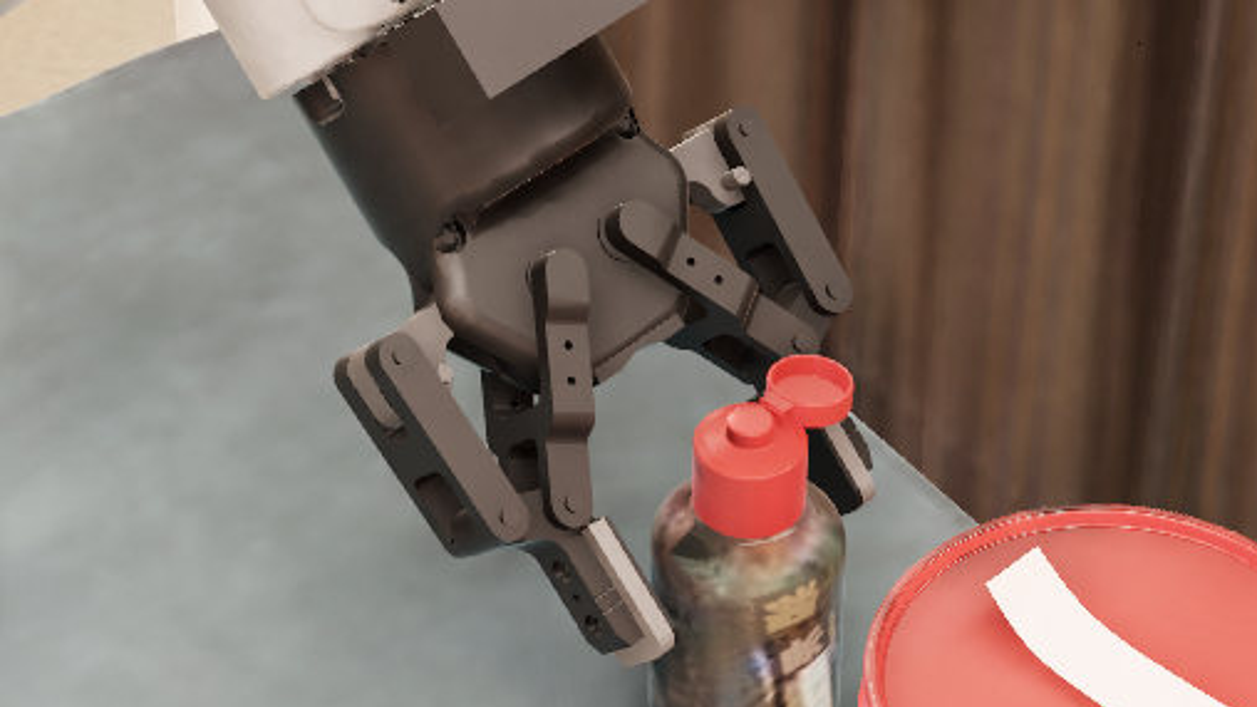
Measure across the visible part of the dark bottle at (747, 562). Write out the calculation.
True span ≈ 5.0 cm
Edge pixels: (649, 559), (845, 566)
Apparent span = √((845 - 649)² + (566 - 559)²) = 196 px
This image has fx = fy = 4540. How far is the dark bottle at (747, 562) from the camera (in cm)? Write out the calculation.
Distance = focal length × true span / apparent span = 4540 × 5.0 / 196 = 115.8 cm
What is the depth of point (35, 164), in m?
1.365
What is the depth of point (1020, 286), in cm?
180.9
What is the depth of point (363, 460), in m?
1.271
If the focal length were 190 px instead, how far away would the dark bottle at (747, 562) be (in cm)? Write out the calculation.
Distance = focal length × true span / apparent span = 190 × 5.0 / 196 = 4.8 cm
